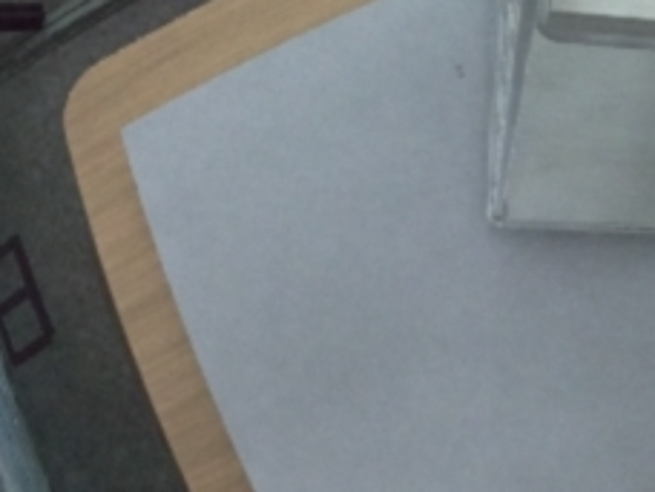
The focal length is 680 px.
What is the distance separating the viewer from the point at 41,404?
101.1 cm

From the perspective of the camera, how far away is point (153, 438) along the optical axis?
965 millimetres

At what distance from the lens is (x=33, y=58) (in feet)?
3.66

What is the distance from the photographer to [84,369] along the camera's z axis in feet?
3.30

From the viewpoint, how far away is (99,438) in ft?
3.22

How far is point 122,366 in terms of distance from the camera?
993 millimetres

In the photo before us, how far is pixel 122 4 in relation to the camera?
109.7 cm

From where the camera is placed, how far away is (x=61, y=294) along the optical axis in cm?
103.4

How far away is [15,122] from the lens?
1113mm
